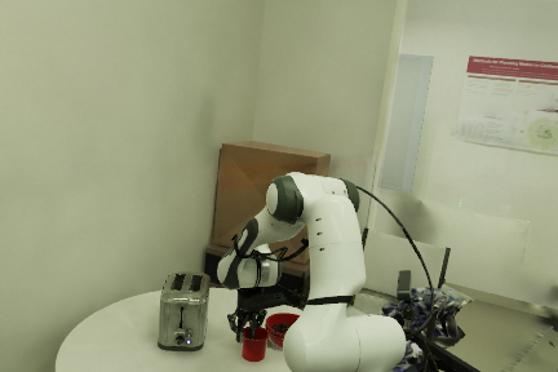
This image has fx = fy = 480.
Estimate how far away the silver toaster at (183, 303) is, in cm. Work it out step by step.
Actual size ≈ 27.3 cm
Edge pixels: (181, 351), (186, 271)
Apparent size = √((186 − 181)² + (351 − 271)²) = 80 px
Depth = focal length × actual size / apparent size = 480 × 27.3 / 80 = 163.8 cm
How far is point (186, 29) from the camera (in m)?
2.04
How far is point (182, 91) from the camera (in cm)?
209.1
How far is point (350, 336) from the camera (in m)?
0.90
